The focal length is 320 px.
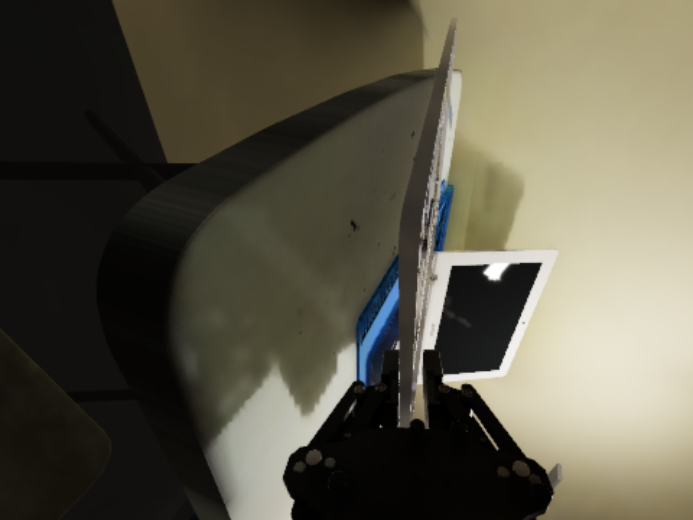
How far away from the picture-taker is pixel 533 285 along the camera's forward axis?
0.464 m

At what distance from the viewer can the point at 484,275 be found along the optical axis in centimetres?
44.9

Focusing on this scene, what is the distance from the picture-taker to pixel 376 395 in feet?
0.468

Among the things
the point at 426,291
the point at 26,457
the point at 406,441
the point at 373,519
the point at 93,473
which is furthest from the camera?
the point at 93,473

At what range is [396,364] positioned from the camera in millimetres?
158

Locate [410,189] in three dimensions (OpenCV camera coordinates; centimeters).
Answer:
(1.9, -1.9, 8.5)

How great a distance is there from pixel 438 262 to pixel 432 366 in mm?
297

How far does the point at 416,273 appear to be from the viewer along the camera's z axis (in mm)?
86

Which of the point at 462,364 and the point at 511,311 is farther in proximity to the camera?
the point at 462,364

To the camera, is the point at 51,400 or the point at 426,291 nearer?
the point at 426,291

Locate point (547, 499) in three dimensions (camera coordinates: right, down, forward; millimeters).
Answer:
(63, 74, 90)

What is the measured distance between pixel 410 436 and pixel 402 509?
0.080 feet

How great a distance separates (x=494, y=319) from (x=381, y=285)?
0.334m

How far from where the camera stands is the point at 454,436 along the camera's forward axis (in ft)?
0.382

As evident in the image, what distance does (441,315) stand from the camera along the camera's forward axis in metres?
0.492

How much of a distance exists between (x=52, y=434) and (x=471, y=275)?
61.6 centimetres

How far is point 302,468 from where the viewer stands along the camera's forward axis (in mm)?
113
